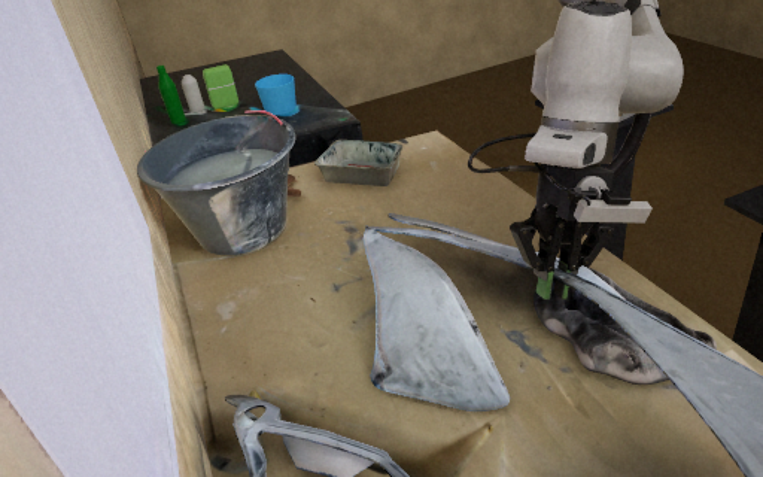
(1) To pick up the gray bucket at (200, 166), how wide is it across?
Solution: About 28 centimeters across.
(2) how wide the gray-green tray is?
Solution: I'd estimate 19 centimeters.
